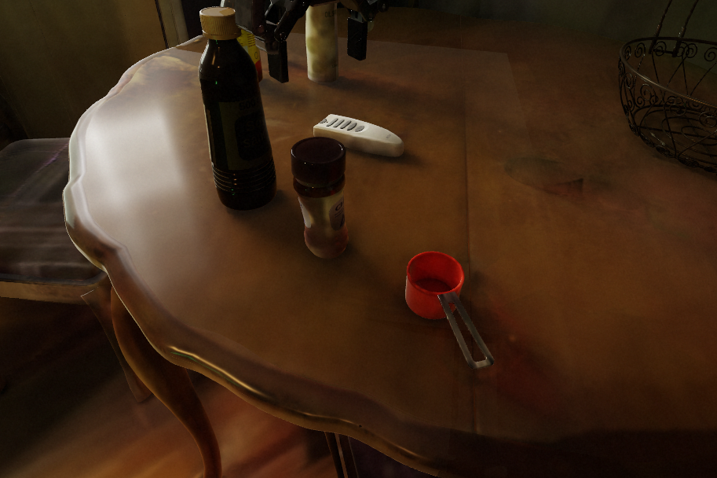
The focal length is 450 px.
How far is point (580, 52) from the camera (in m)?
1.023
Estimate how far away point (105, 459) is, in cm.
97.4
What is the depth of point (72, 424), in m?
1.029
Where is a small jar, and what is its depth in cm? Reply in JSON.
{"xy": [320, 215], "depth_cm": 41.6}
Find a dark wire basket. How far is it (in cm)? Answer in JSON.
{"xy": [674, 51], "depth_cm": 76.9}
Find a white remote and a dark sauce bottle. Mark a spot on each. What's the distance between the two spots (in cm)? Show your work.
White remote: pixel (358, 136), depth ≈ 61.0 cm
Dark sauce bottle: pixel (236, 69), depth ≈ 41.8 cm
Offset in the image plane ≈ 10.8 cm
Depth offset = 61.0 − 41.8 = 19.2 cm
Total distance = √(offset in the image plane² + depth offset²) = √(10.8² + 19.2²) = 22.0 cm
